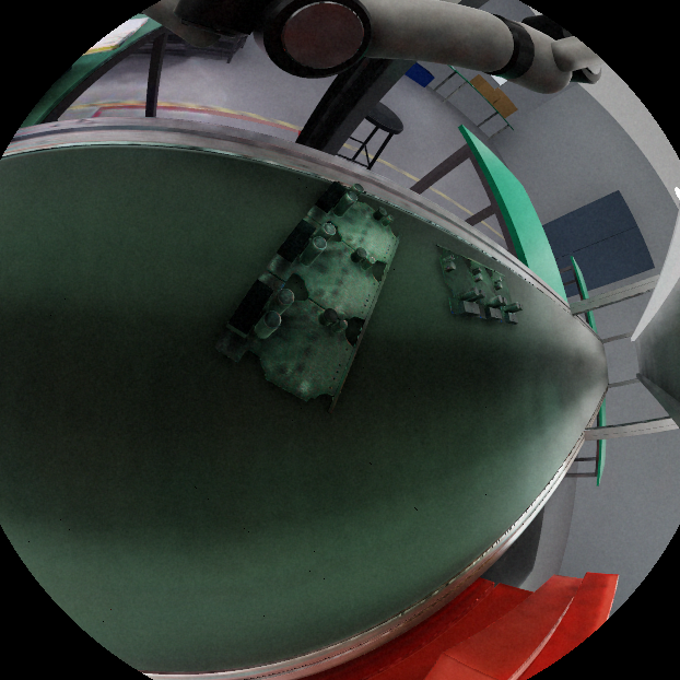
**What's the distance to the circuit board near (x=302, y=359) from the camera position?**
16.1 cm

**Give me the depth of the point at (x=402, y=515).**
17.7 cm

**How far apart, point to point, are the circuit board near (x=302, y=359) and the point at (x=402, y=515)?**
14.9 cm

